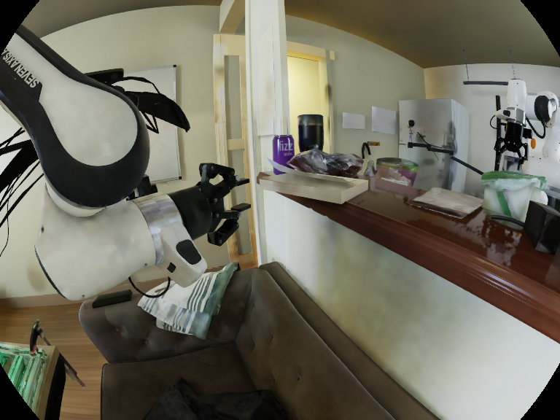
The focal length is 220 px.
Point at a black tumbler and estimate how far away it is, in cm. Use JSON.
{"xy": [311, 124], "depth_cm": 64.4}
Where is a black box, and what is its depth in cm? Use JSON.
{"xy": [529, 222], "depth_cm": 18.0}
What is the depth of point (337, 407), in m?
0.30
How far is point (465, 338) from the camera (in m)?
0.21
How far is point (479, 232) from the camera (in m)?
0.21
